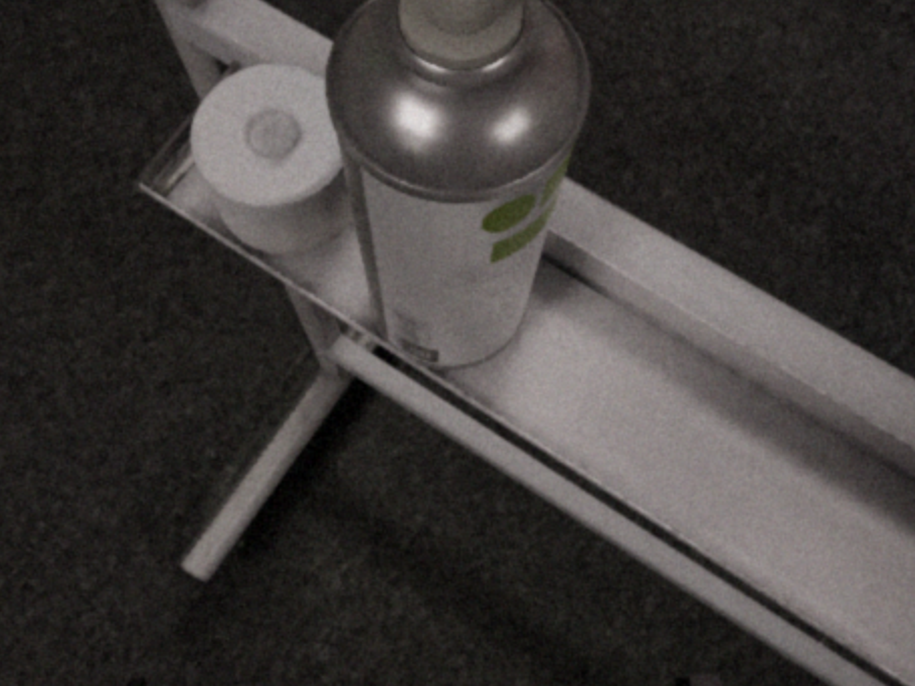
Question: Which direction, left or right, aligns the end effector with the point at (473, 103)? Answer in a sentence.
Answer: Compared with the jaws, the point at (473, 103) is off to the right.

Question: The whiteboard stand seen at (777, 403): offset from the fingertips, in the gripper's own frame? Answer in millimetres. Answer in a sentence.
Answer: In the end effector's own frame, reaching the whiteboard stand seen at (777, 403) takes a move of 142 millimetres right, 28 millimetres down and 180 millimetres forward.

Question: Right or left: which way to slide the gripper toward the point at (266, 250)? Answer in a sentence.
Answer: The point at (266, 250) is positioned to the gripper's left.

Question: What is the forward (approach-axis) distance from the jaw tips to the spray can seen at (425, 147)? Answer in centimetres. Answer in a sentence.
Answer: Looking down the gripper's axis, the fingertips are behind the spray can seen at (425, 147) by 7.7 centimetres.

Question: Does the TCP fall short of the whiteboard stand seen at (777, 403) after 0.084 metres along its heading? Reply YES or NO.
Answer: YES

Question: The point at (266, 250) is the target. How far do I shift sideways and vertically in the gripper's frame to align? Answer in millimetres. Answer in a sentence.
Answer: The in-plane displacement from the gripper axis to the point at (266, 250) amounts to 66 millimetres left and 24 millimetres up.

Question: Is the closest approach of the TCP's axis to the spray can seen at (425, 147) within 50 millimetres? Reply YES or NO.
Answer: NO

